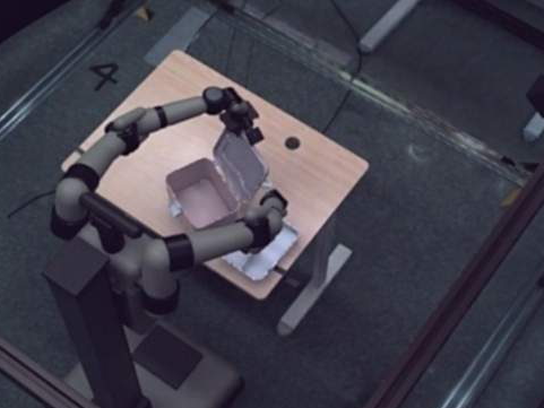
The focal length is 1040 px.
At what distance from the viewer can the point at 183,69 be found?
11.490 feet

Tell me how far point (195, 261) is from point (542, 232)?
1.864 meters

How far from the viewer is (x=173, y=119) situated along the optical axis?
2825mm

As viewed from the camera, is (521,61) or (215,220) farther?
(521,61)

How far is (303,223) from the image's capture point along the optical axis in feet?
10.534

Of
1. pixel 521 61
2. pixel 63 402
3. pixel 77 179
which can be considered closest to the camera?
pixel 63 402

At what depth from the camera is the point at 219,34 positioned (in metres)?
4.377

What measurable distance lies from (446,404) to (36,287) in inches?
59.80

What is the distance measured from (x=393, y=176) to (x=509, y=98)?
626 mm

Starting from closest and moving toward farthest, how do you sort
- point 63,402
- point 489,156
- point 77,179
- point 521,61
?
point 63,402, point 77,179, point 489,156, point 521,61

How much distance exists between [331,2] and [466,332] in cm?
159.1

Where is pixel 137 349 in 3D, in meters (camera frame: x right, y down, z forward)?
(-0.447, 0.484, 3.446)

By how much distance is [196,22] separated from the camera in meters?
4.408

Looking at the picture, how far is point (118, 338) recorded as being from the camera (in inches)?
110.80

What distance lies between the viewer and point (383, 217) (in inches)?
155.24

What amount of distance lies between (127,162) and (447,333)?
6.256ft

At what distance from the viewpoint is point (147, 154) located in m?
3.330

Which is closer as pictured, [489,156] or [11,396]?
[11,396]

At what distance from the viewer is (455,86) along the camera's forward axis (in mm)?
4258

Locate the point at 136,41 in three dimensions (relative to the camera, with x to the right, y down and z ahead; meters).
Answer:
(-0.568, -0.682, 4.353)

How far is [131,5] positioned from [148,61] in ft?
0.983

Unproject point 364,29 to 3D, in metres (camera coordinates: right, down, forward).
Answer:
(0.393, -0.739, 4.401)

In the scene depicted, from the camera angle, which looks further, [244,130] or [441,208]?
[441,208]
